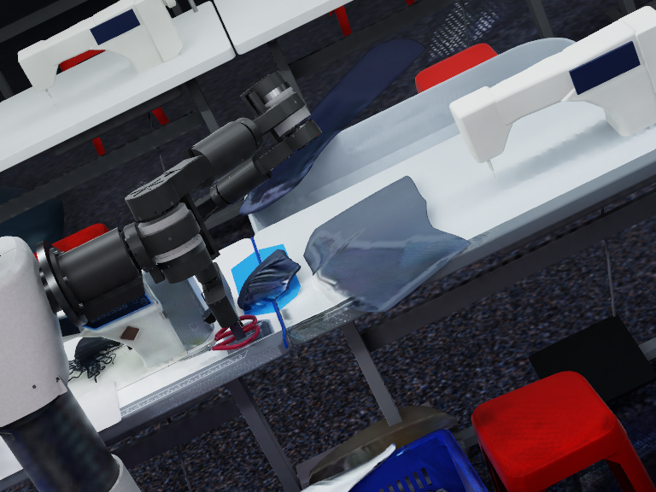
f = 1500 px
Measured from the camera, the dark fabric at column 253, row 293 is 3.43 meters away.
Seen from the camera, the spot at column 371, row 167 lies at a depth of 4.06 meters.
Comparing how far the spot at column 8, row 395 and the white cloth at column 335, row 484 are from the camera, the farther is the white cloth at column 335, row 484.
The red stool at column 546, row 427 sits 3.17 meters from the camera.
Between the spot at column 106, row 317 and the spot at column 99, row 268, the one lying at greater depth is the spot at column 106, row 317.
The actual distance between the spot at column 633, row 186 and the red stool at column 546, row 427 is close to 0.62 meters.
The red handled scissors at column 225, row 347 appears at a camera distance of 3.28 meters.
